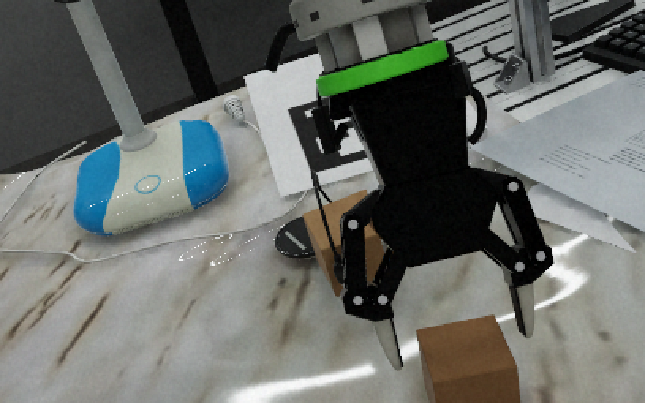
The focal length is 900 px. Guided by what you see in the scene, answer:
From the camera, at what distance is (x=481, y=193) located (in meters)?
0.574

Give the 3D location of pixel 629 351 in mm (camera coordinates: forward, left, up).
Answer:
(630, -217, -106)

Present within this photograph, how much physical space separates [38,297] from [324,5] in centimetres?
48.1

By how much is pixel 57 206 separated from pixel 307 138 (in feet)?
0.946

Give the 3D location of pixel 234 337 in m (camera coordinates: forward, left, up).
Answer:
(0.751, 0.073, -0.113)

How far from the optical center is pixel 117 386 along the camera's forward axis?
2.425 ft

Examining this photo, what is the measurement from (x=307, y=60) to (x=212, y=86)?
1.313 meters

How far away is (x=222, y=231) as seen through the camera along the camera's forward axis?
886 millimetres

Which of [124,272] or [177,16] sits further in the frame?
[177,16]

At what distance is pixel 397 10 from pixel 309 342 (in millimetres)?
291

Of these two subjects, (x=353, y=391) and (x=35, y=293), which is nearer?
(x=353, y=391)

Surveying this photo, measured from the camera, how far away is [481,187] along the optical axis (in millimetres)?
574

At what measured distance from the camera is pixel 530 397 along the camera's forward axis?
61.9 cm

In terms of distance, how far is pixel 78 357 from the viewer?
30.77 inches

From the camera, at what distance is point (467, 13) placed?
1.166m

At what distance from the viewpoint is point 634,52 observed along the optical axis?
0.939m

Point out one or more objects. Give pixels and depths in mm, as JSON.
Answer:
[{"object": "white printed paper sheet", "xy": [618, 146], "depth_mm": 807}, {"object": "light-brown block", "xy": [457, 359], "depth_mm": 587}]

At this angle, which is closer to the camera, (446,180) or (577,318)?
(446,180)
